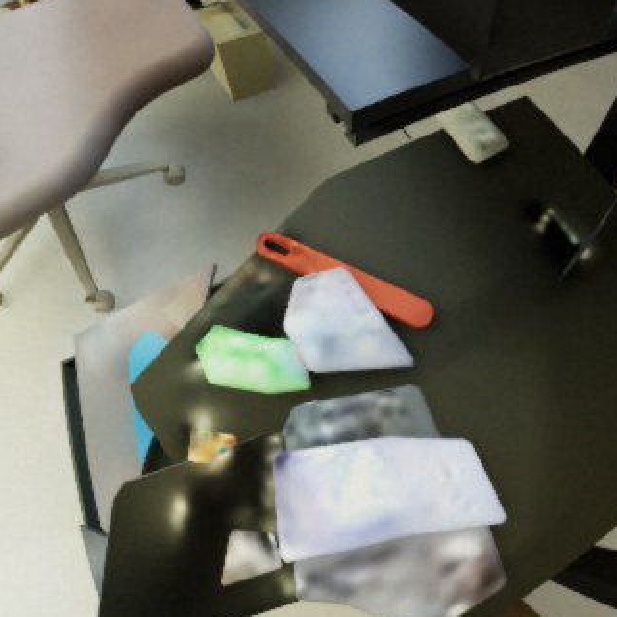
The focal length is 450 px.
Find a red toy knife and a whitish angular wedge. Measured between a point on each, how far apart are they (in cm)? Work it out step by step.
Red toy knife: pixel (304, 264), depth ≈ 39.2 cm
Whitish angular wedge: pixel (316, 308), depth ≈ 35.2 cm
Offset across the image ≈ 3.7 cm
Depth offset = 39.2 - 35.2 = 4.0 cm
Total distance = √(offset across the image² + depth offset²) = √(3.7² + 4.0²) = 5.4 cm
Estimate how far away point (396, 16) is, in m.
0.13
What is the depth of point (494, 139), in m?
0.41
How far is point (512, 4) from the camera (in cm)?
9.3
